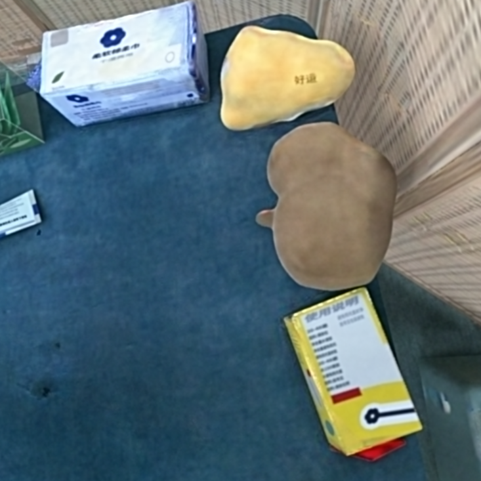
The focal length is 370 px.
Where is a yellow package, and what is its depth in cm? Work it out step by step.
Pixel: (336, 340)
Opposite edges: (310, 390), (393, 357)
Apparent size = sqrt((393 - 310)^2 + (390 - 357)^2) = 89 px
Real size: about 10.9 cm
Distance from the camera = focal length * real size / apparent size = 370 * 10.9 / 89 = 45.3 cm
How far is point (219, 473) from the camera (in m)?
0.483
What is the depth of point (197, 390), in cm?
50.5
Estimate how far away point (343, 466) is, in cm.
46.4
